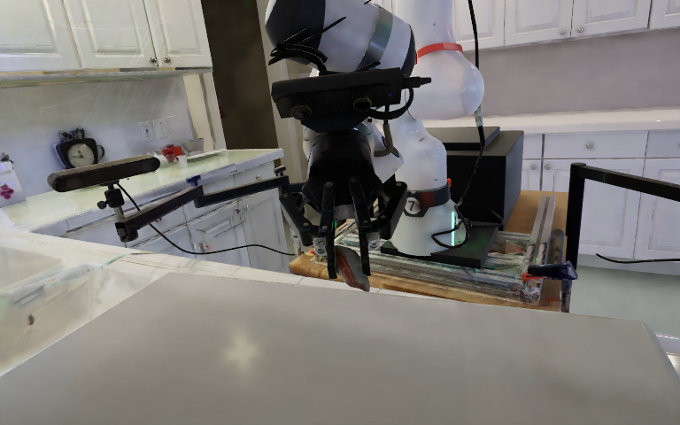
- further back: the surface at (261, 202) or the surface at (25, 5): surface at (261, 202)
- further back: the surface at (549, 328) or the surface at (338, 98): surface at (338, 98)
- further back: the surface at (274, 416) or the surface at (421, 113): surface at (421, 113)
- the surface at (292, 38) range from camera (mm): 421
- 3D dist the surface at (261, 202) to the surface at (25, 5) (mm): 1304
- d(the surface at (421, 113), the surface at (274, 416)) (mm): 684
